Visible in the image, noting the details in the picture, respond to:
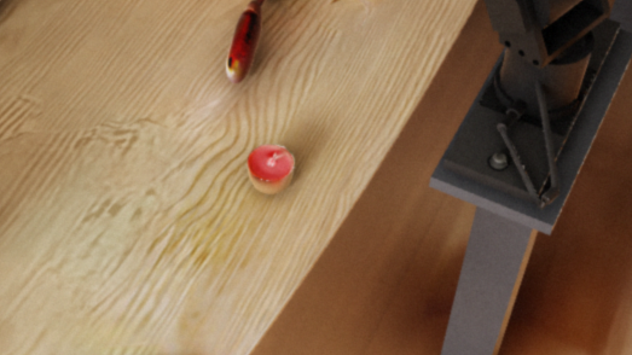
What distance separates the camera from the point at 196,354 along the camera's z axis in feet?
2.33

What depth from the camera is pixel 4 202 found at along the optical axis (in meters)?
0.78

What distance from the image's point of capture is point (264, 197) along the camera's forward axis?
0.79 meters

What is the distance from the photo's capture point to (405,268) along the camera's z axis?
4.176 feet

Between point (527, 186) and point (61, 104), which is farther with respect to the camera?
point (61, 104)

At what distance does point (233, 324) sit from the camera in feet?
2.38

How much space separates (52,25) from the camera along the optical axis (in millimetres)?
902

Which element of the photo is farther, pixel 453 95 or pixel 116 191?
pixel 453 95

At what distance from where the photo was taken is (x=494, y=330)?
1.07 meters

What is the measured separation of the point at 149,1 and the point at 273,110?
16.8 centimetres

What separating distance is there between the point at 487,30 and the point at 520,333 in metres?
0.50

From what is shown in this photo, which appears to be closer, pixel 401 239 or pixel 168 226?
pixel 168 226

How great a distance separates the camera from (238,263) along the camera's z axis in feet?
2.48

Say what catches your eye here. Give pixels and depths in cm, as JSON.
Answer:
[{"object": "red candle", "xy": [265, 175], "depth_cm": 78.0}, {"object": "reddish-brown brush", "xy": [247, 47], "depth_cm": 85.4}]

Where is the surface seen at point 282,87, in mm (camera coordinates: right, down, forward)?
(-28, -73, 864)

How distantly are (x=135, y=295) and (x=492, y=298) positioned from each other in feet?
1.39

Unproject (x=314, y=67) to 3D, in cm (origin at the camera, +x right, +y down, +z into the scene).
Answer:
(-0.1, -9.2, 87.9)

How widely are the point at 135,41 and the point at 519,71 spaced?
12.56 inches
